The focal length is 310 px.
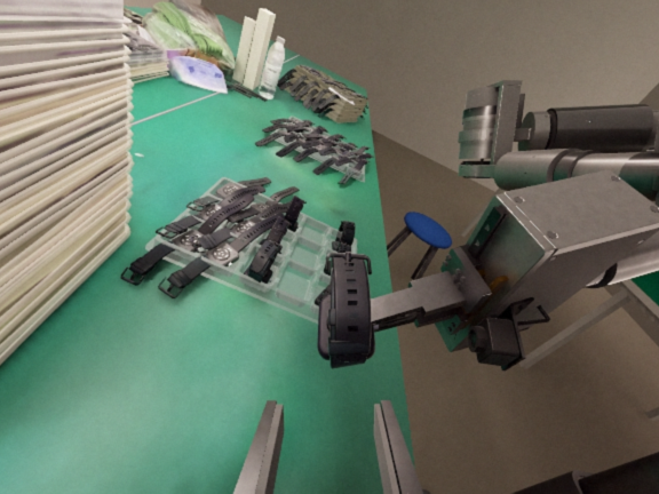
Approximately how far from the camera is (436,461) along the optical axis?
1.17 metres

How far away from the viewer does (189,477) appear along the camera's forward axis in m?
0.26

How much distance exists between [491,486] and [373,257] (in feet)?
3.89

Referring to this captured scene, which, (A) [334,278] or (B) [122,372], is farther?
(B) [122,372]

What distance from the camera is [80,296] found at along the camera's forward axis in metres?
0.33

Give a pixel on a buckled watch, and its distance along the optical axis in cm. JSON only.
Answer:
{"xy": [335, 318], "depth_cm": 16.1}

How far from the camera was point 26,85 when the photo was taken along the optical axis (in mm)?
202

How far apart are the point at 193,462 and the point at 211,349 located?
0.362ft

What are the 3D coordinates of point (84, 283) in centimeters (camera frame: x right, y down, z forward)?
(-27.9, 4.1, 34.7)

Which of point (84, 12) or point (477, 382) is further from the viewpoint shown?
point (477, 382)

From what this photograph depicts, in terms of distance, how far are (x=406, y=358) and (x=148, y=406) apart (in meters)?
1.39

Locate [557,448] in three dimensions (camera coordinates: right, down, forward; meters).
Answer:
(1.097, 0.970, 1.470)

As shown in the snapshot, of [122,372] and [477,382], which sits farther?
[477,382]

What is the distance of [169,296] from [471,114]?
1.749ft

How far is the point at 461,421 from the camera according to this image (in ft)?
4.45

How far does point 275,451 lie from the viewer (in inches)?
4.36

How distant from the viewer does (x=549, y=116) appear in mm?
492

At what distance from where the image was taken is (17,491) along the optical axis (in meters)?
0.22
